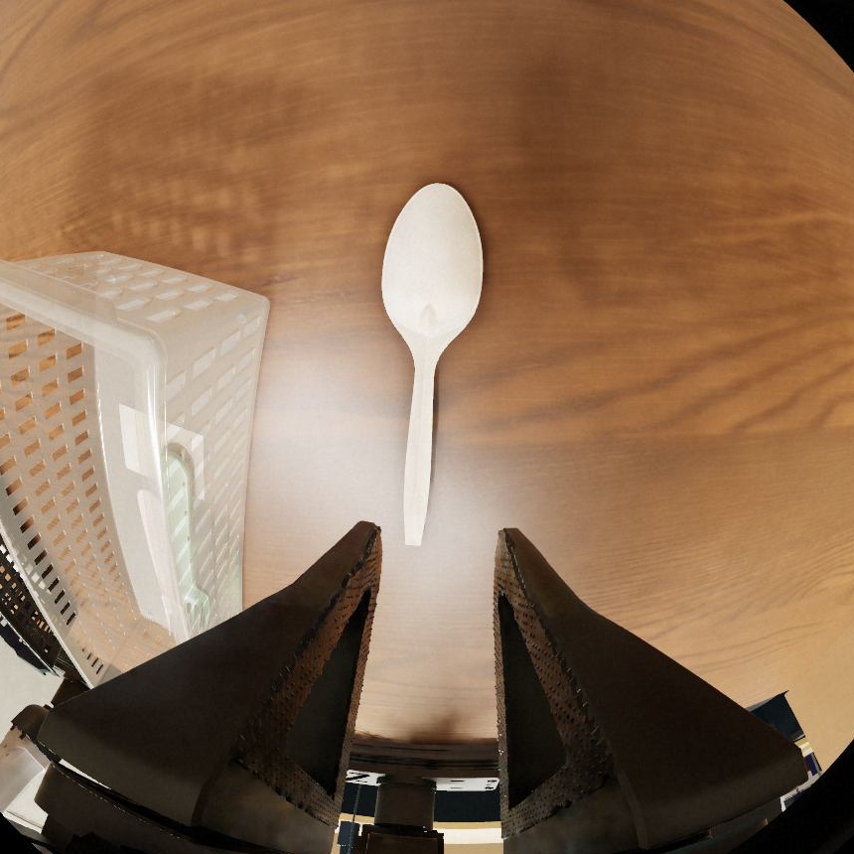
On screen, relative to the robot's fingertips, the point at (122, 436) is higher.
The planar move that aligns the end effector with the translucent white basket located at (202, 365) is 11 centimeters left and 2 centimeters up.
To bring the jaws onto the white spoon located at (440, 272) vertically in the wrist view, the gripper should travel 5 centimeters up.
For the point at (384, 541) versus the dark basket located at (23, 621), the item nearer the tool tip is the point at (384, 541).
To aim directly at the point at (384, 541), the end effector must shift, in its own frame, down.
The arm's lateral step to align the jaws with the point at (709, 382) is 12 centimeters right.
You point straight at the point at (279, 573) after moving 10 centimeters left and 12 centimeters down.
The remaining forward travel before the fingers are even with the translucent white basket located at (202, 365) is 9 centimeters.
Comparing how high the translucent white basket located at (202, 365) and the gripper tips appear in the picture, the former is higher.
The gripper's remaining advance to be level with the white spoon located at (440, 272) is 7 centimeters.
